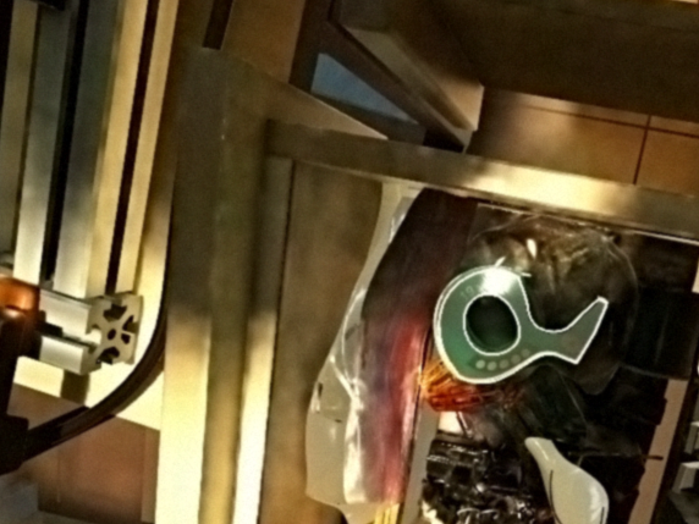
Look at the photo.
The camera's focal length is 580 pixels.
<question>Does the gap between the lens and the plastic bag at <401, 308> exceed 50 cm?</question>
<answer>no</answer>
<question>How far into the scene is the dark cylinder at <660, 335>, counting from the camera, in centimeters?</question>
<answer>approx. 26.8 cm</answer>
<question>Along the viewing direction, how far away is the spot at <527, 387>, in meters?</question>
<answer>approx. 0.306 m</answer>
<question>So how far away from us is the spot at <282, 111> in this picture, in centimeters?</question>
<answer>approx. 27.1 cm</answer>
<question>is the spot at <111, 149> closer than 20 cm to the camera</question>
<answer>no</answer>
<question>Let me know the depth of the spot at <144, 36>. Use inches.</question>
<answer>approx. 13.8 in</answer>
